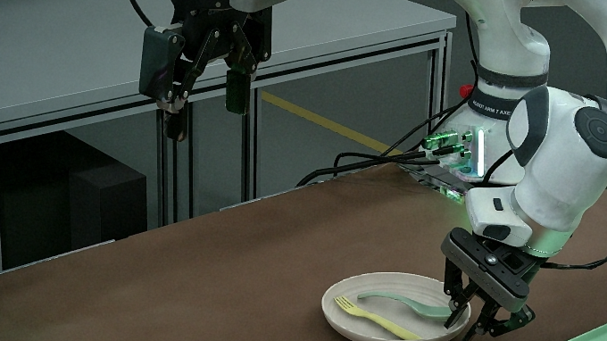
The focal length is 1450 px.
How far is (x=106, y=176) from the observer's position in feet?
9.77

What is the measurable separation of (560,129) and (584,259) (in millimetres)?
514

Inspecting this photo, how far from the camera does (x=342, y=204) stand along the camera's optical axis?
90.98 inches

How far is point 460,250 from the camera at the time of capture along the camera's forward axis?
1.72 meters

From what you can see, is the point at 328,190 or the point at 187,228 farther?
the point at 328,190

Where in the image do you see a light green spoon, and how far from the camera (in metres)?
(428, 311), 1.950 metres

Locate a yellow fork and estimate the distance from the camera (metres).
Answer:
(403, 333), 1.878 metres

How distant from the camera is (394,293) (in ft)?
6.58

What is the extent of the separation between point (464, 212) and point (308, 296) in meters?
0.39

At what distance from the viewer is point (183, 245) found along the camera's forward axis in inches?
84.75

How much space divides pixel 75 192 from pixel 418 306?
1.23 meters

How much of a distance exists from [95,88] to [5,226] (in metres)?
0.36

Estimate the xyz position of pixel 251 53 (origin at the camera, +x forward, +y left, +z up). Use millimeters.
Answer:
(1269, 46, 103)

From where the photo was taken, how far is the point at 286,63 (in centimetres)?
309.1

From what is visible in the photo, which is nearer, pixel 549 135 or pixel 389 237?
pixel 549 135

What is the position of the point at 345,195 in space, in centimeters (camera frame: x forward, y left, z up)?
(234.9, -6.7, -4.0)

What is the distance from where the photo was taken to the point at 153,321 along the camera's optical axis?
1929 mm

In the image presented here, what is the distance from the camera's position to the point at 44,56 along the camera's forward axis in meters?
3.00
